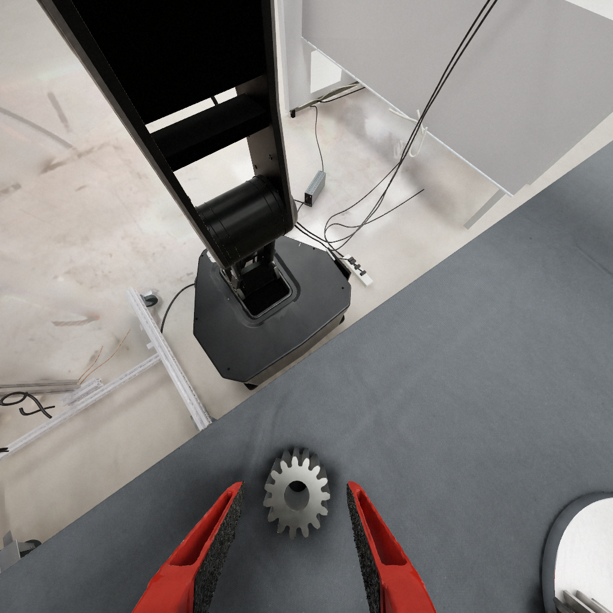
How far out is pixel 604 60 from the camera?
608 millimetres

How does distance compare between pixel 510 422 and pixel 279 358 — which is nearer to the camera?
pixel 510 422

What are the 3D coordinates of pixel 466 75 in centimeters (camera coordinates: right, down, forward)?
(62.7, -90.7, 85.1)

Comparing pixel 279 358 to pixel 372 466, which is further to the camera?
pixel 279 358

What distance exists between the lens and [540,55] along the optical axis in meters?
0.688

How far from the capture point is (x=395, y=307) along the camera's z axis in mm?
206

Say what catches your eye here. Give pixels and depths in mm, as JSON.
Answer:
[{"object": "charger", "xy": [317, 184], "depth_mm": 1366}, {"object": "gear", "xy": [313, 504], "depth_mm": 134}]

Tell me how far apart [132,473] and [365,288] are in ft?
4.534

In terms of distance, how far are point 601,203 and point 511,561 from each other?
372 millimetres

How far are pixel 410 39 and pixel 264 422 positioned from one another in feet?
5.038

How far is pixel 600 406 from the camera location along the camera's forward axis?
177 millimetres

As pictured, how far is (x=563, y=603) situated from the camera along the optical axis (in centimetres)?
12.9

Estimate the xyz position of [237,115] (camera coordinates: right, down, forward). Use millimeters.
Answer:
(-91, -251, 284)

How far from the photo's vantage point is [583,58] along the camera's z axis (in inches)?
24.88

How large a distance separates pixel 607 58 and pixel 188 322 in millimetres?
1748

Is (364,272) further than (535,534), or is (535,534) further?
(364,272)

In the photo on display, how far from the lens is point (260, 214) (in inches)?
15.76

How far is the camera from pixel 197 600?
77 millimetres
